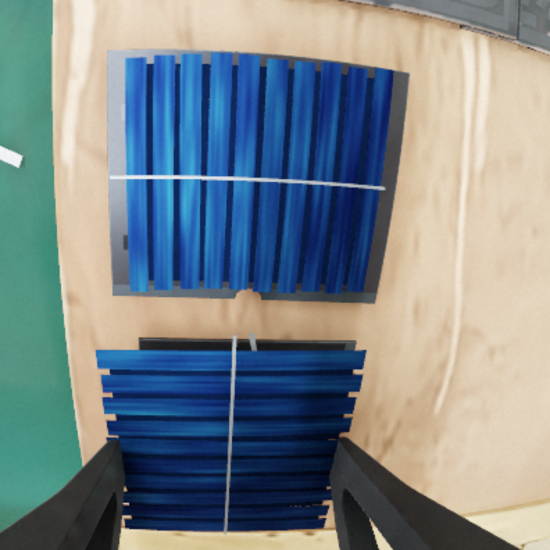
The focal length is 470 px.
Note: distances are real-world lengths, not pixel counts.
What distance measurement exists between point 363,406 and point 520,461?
0.101 meters

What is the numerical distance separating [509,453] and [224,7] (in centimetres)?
20.8

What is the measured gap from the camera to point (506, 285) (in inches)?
6.08

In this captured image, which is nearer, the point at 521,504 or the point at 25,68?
the point at 25,68

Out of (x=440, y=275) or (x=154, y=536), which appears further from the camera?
(x=154, y=536)

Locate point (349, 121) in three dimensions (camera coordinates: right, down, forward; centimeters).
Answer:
(2.0, -4.1, 12.2)

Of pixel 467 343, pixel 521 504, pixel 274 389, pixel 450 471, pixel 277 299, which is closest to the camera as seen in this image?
pixel 274 389

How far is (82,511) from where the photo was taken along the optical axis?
78 mm

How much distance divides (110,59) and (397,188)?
0.284 ft

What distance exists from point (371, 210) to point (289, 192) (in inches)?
0.96

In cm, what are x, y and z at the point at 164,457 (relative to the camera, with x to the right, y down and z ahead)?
(-2.9, 5.0, 12.0)

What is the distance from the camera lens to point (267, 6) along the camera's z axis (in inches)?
4.34

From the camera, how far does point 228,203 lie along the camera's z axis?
126mm

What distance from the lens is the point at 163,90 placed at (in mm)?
111

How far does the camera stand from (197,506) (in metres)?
0.129

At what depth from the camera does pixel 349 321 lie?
150 millimetres

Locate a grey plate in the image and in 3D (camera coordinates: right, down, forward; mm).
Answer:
(115, 102), at (-39, -45, 111)

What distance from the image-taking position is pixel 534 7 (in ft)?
0.375
